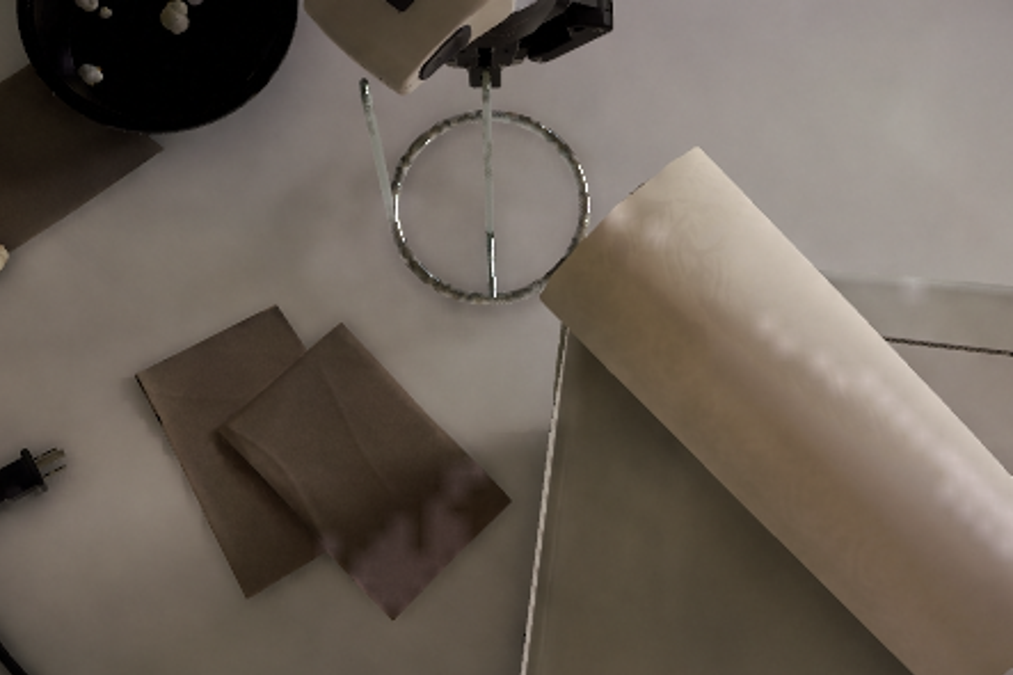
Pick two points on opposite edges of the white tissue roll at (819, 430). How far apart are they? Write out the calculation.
Physical size ≈ 10.1 cm
Opposite edges: (745, 505), (896, 354)
Size in pixels = √((896 − 745)² + (505 − 354)²) = 214 px
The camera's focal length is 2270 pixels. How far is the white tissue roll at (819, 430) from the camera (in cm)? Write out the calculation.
Depth = focal length × physical size / size in pixels = 2270 × 10.1 / 214 = 107.1 cm
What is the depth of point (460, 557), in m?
1.44
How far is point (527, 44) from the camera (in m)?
1.16
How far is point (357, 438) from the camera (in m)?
1.46
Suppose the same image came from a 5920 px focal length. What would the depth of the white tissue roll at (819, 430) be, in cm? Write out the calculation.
Depth = focal length × physical size / size in pixels = 5920 × 10.1 / 214 = 279.4 cm
